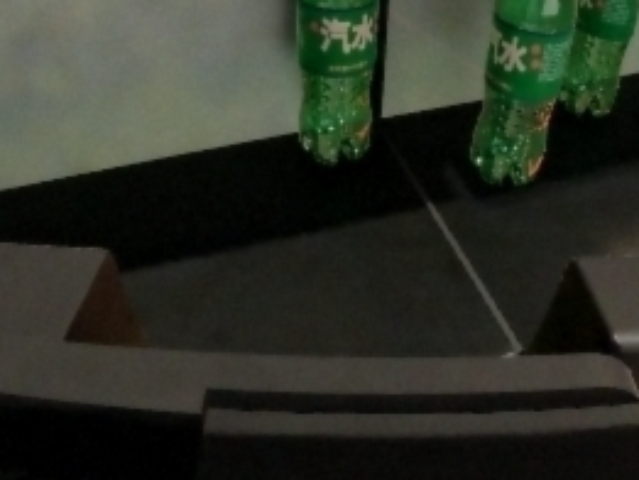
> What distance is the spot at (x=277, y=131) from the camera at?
58.3 centimetres
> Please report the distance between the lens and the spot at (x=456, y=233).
50.1 centimetres
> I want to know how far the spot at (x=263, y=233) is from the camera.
50.1 centimetres
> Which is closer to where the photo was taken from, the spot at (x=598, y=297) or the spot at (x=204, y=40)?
the spot at (x=598, y=297)
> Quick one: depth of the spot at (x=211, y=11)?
48.3 centimetres
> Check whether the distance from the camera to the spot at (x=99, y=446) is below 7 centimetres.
yes
